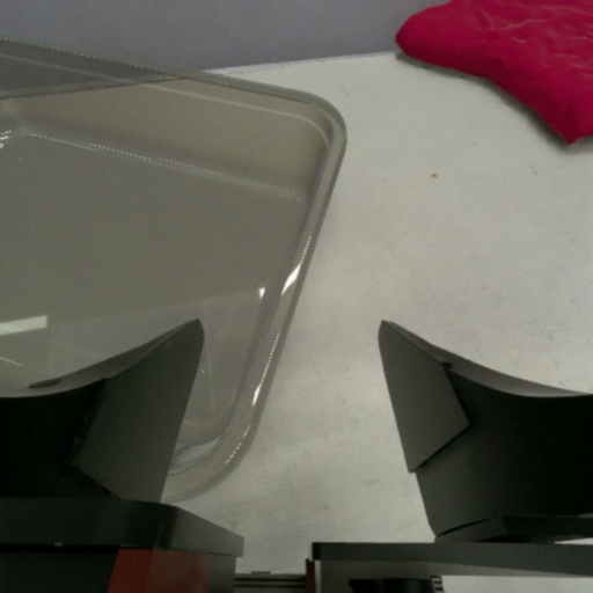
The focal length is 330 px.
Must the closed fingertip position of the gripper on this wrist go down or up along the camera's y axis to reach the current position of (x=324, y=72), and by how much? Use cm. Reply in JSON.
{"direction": "up", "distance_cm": 30.7}

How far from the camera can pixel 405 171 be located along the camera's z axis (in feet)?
1.187

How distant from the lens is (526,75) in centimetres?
37.5

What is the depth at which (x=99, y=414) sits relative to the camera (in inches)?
3.01

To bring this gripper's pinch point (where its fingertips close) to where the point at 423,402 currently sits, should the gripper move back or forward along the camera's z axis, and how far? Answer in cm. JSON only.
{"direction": "back", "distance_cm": 4.1}

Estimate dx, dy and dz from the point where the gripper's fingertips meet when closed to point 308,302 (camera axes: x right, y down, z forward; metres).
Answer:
(0.014, -0.004, 0.155)

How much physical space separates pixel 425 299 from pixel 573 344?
0.424 feet

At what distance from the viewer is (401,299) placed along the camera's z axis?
299mm

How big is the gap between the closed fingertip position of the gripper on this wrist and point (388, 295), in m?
0.181

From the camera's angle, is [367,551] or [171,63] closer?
[367,551]

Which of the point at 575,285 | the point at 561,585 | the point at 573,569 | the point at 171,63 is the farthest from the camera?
the point at 171,63

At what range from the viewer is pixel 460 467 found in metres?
0.084

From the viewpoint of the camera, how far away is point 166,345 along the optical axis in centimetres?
11.4

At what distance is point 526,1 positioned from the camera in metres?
0.424

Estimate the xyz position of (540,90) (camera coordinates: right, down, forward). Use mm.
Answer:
(277, -234, 370)

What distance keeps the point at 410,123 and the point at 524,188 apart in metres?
0.148

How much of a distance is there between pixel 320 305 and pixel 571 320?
225 mm

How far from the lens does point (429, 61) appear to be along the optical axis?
427 millimetres

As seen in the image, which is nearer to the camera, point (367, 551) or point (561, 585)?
point (367, 551)

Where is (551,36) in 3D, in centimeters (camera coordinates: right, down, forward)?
(30.6, -31.2, 39.0)

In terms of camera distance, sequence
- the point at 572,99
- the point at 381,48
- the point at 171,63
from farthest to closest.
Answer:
the point at 381,48 → the point at 171,63 → the point at 572,99

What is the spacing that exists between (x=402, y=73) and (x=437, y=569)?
52.0 centimetres

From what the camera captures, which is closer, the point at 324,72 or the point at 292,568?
the point at 292,568

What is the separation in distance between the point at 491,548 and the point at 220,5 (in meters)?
0.574

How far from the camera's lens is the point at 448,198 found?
1.138 feet

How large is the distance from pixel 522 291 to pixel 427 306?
0.092 metres

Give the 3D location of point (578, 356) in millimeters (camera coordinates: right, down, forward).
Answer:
(242, 51, 279)
